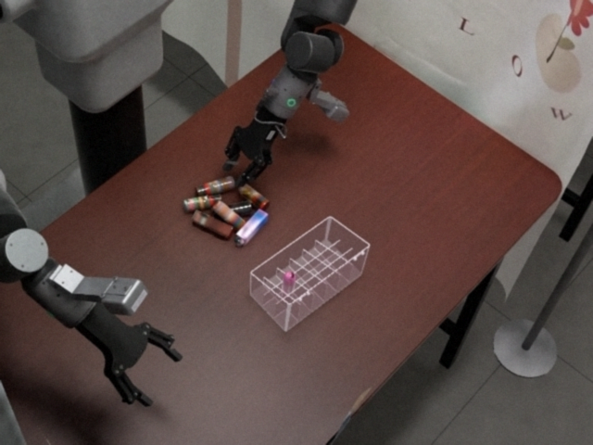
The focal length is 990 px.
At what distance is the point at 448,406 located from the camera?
7.744ft

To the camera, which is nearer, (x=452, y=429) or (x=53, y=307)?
(x=53, y=307)

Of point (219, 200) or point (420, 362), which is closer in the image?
point (219, 200)

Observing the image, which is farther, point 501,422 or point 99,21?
point 501,422

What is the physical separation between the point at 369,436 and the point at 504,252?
754mm

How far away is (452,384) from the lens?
239.4cm

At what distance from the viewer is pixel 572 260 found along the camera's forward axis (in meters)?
2.11

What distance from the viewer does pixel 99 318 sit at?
1.34m

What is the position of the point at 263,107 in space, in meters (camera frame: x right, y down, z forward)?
(-0.054, -0.190, 1.634)

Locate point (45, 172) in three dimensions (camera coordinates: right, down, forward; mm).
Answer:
(-670, -133, 2649)

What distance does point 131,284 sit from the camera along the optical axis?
124.2 cm

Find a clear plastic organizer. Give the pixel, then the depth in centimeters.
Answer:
(330, 244), 170.6 centimeters

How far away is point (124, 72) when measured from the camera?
160.2cm

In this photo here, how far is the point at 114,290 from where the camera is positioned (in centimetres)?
124.3

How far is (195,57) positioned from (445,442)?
4.395 ft

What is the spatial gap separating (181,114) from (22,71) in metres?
0.48

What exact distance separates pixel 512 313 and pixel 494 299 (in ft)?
0.19

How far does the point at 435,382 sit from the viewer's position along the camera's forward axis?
2.39m
